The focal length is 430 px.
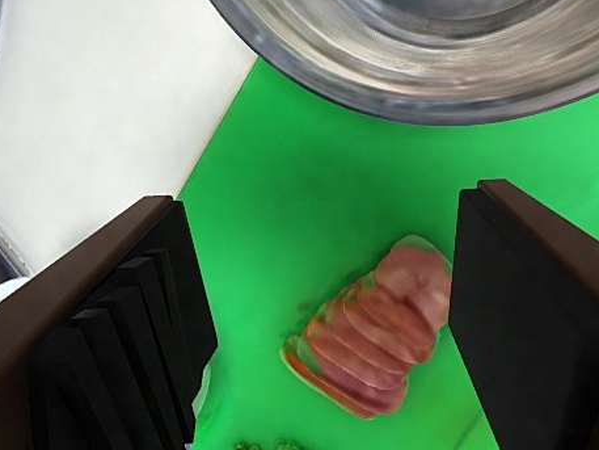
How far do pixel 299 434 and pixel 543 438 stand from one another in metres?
0.299

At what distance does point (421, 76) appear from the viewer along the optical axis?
0.535 feet

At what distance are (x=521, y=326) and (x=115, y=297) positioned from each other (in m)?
0.040

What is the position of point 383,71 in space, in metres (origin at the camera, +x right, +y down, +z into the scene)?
(0.035, -0.057, 0.166)

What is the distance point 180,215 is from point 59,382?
31 millimetres

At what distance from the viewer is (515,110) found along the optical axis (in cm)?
13.4

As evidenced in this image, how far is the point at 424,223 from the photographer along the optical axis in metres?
0.228

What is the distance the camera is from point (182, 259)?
63 mm

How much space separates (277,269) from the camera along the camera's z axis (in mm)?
273

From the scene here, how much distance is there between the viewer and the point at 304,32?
0.173 meters

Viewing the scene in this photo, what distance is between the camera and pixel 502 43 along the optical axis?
0.577 feet

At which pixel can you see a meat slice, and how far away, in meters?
[431, 281], 0.227 meters

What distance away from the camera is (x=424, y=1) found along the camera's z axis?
0.197 metres

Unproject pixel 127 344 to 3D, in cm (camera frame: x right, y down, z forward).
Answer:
(-1.6, 1.2, 4.3)
